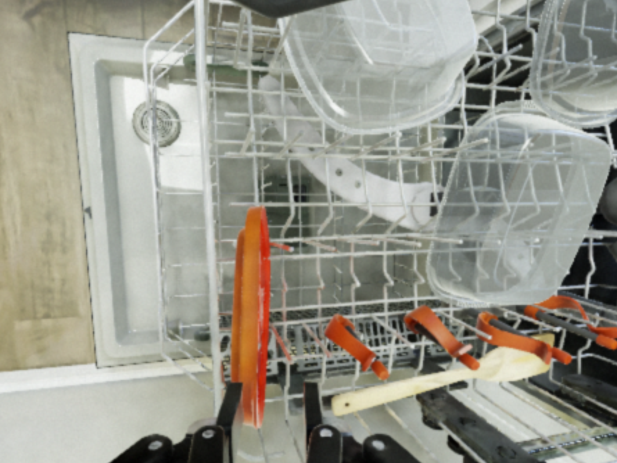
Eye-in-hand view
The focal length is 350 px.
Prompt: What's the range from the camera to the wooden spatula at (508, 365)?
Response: The depth is 446 mm.

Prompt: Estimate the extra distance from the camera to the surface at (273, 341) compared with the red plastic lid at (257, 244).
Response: Approximately 291 mm.

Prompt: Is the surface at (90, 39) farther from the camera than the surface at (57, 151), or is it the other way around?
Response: The surface at (57, 151) sits farther back.

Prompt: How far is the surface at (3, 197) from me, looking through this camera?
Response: 716 mm.

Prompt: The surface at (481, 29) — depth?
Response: Depth: 669 mm.

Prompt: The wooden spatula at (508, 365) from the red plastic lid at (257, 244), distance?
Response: That's roughly 396 mm.

